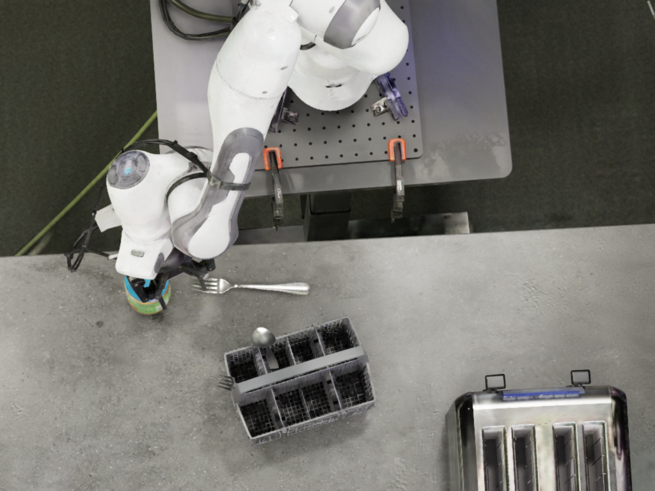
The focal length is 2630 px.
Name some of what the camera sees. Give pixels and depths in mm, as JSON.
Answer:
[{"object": "grey cutlery basket", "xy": [253, 351], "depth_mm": 4336}, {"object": "silver fork", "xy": [294, 287], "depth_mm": 4429}]

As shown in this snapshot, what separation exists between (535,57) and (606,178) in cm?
29.8

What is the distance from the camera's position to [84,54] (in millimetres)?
5501

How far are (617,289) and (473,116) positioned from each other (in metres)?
0.386

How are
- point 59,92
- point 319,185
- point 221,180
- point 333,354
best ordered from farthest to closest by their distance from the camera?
point 59,92 > point 319,185 > point 333,354 > point 221,180

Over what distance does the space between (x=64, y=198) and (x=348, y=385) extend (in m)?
1.234

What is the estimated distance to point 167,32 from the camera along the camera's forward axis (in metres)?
4.515

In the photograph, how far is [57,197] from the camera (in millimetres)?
5436

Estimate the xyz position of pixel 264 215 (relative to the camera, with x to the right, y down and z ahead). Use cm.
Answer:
(-13.1, -6.2, 544.2)

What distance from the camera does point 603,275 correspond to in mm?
4456

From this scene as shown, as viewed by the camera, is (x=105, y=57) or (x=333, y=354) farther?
(x=105, y=57)

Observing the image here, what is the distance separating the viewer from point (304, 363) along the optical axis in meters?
4.188

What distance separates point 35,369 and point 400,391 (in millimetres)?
612

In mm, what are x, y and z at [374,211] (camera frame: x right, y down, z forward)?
(98, -70, 5452)

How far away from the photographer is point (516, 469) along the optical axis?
4330 mm

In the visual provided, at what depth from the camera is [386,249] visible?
4454mm

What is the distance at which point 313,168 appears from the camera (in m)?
4.475
